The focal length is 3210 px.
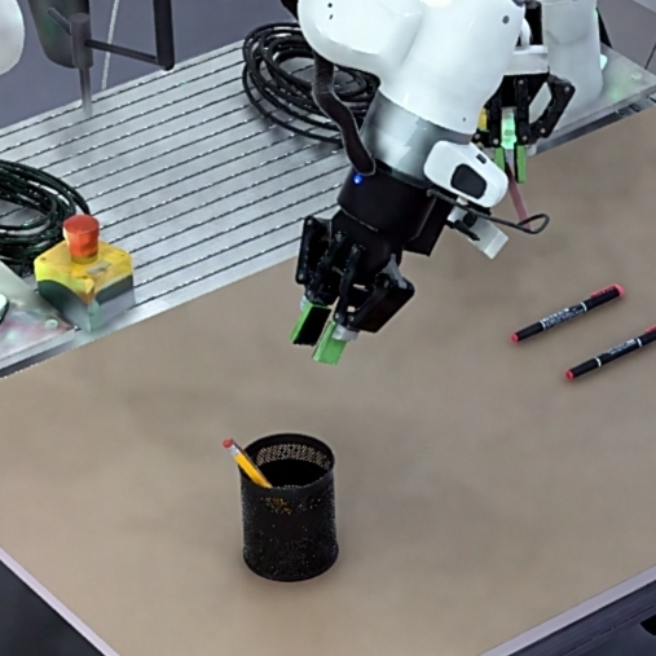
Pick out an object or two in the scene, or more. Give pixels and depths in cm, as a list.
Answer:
- black marker pen (551,321): 305.1 cm
- emergency stop button (80,276): 329.0 cm
- black mesh pen holder (303,560): 273.6 cm

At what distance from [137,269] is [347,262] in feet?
2.481

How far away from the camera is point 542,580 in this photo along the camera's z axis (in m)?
2.736

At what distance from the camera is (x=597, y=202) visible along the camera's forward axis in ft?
10.647

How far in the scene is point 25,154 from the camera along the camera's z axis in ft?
11.877

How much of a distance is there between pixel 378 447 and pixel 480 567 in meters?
0.200

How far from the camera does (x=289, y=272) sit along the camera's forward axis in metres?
3.155

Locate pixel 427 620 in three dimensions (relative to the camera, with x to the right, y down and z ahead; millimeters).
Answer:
(84, 246, 2696)

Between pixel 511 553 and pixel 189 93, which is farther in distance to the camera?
pixel 189 93

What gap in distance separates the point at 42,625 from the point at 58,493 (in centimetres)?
91.4

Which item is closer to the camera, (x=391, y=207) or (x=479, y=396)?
(x=391, y=207)

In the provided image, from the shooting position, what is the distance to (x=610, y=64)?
3.710m

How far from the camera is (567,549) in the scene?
2770 millimetres

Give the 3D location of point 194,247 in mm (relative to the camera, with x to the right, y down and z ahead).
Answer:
(-143, -86, 3446)

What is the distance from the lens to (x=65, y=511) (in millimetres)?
2839

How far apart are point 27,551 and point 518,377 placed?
0.504m

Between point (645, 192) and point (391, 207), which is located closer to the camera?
point (391, 207)

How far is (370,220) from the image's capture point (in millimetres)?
2651
